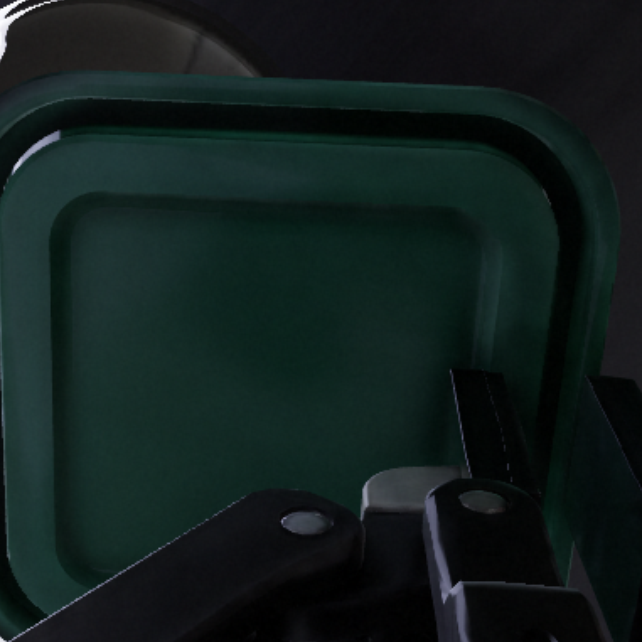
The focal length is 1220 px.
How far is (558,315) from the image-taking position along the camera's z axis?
16.8 cm

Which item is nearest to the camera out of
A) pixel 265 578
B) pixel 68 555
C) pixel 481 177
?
pixel 265 578

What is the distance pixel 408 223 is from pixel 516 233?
0.55 inches

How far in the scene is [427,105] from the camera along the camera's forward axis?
153 millimetres

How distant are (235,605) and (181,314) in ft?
0.21

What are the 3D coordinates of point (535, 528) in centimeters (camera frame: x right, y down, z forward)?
(2.1, 2.0, 12.0)

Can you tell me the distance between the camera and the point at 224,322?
0.17 meters

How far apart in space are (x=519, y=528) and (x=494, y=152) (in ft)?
0.18

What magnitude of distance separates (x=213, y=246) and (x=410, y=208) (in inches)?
1.04

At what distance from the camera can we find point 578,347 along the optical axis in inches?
6.51

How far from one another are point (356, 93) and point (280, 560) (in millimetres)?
65

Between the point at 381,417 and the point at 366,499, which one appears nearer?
the point at 366,499

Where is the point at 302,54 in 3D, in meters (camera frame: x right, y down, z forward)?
(-0.004, -0.062, 0.285)

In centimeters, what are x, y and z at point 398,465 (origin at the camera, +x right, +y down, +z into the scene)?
(1.1, 2.0, 17.2)

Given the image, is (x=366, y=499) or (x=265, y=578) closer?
(x=265, y=578)

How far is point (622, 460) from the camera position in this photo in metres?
0.14

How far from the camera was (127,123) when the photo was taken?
159 mm

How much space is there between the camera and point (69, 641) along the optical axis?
0.10m

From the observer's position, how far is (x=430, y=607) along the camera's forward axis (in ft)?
0.40

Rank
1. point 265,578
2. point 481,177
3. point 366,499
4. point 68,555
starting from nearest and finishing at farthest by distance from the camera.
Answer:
1. point 265,578
2. point 366,499
3. point 481,177
4. point 68,555

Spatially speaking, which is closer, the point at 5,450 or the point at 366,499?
the point at 366,499

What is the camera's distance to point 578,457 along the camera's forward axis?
0.546 feet
